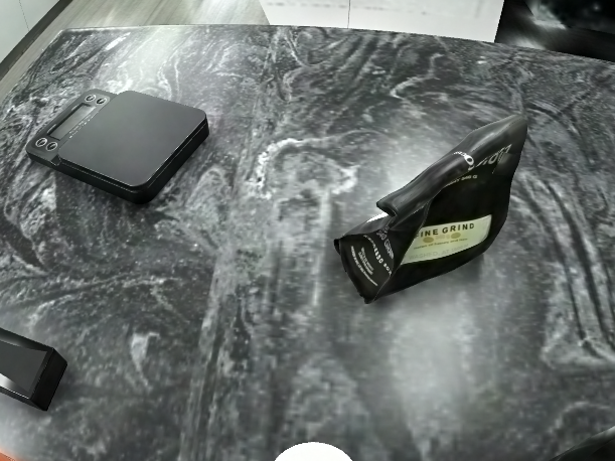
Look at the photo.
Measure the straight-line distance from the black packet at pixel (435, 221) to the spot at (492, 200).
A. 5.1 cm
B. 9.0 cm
A
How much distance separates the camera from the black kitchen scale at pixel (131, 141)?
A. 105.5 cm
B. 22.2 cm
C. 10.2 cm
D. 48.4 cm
D
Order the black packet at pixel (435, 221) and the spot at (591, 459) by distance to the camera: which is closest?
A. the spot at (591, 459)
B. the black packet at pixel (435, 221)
A
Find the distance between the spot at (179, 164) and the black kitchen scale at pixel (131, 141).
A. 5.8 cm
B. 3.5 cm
A
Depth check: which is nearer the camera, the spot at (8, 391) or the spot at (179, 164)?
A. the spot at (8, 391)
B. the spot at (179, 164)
A
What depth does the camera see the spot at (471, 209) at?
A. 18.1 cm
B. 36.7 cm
B
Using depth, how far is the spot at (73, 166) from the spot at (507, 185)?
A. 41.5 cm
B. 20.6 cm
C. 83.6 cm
A
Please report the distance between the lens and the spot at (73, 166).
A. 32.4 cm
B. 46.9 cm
B
